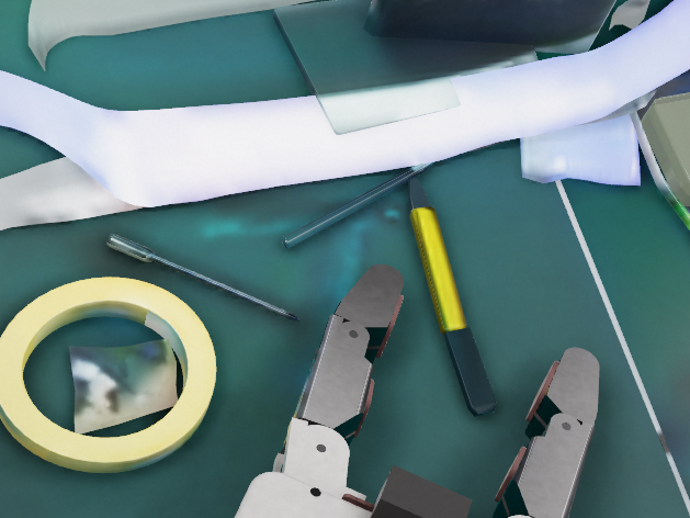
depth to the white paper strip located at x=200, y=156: 0.98 m
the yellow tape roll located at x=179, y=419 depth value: 0.89 m
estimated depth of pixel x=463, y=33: 1.03 m
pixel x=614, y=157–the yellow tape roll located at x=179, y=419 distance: 0.32 m
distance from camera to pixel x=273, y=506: 0.80 m
